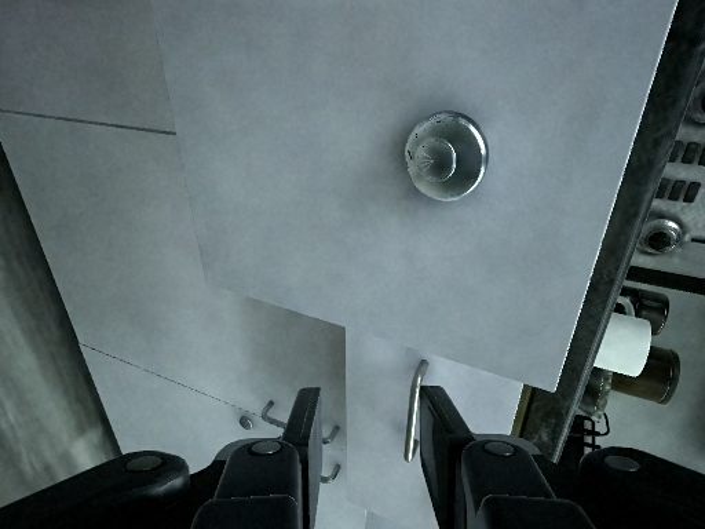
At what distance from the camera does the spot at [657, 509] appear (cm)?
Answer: 6.1 cm
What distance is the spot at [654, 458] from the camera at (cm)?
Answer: 7.1 cm
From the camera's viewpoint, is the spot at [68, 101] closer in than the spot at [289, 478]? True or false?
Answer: false
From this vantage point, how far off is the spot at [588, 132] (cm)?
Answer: 11.1 cm
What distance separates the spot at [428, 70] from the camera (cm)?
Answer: 12.1 cm
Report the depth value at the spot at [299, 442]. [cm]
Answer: 8.4 cm
